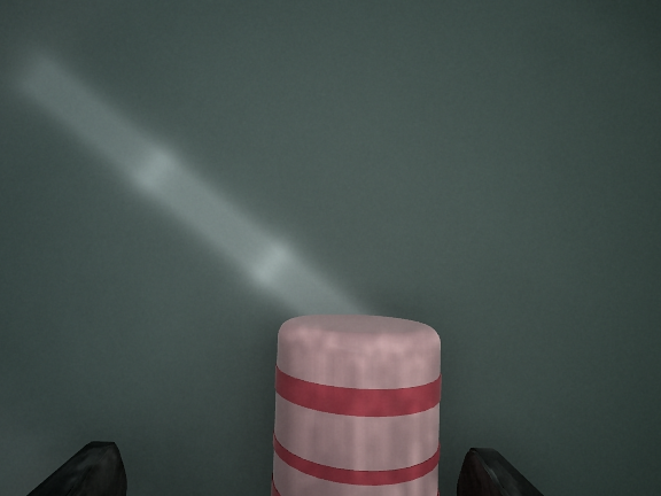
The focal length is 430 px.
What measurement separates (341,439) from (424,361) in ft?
0.062

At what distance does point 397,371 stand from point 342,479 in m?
0.020

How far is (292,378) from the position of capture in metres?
0.075

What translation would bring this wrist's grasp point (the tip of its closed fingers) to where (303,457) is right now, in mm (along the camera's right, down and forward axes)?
(4, -11, -21)

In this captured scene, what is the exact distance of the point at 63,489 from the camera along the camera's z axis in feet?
0.231

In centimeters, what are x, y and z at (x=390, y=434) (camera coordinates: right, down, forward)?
(1.0, 3.1, 7.0)

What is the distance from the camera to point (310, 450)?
0.072 metres

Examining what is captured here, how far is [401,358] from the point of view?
7.1 centimetres

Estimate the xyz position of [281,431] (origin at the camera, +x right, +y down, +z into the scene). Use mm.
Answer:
(-9, 34, 77)

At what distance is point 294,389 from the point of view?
74 millimetres

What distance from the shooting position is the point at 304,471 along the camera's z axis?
0.072 metres

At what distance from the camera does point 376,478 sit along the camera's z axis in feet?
0.227

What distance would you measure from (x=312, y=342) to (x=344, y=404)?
0.037 ft

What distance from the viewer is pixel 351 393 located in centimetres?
7.0

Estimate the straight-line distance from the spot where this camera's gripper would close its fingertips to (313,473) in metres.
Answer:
0.025

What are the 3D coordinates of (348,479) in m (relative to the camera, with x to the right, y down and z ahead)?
(0.003, 0.038, 0.069)

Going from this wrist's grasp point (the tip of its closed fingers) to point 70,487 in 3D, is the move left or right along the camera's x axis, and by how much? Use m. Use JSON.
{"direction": "left", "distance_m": 0.037}

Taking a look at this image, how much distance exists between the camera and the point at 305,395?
72 mm

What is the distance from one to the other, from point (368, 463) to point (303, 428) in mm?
12
